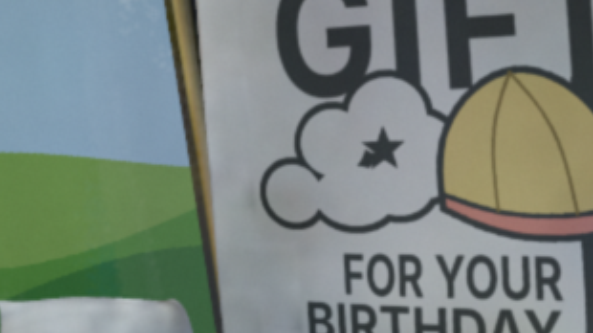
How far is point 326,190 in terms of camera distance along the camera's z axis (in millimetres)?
798

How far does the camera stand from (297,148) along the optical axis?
0.804m

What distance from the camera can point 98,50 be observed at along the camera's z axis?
0.925 m

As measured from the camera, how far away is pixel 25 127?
2.942ft

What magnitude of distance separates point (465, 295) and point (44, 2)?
14.07 inches

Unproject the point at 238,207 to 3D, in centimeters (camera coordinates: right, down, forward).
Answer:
(-3.6, 2.5, 82.9)

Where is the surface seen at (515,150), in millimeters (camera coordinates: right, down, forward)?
(121, -9, 741)

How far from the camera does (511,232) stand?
748mm

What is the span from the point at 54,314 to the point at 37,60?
23.3 centimetres

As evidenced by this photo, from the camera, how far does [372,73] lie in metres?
0.781

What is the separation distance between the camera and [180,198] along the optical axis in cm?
94.3

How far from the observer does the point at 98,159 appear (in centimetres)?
91.8

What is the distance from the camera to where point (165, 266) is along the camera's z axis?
0.934m

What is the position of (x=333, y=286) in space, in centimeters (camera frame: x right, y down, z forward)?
(2.2, 7.1, 80.4)
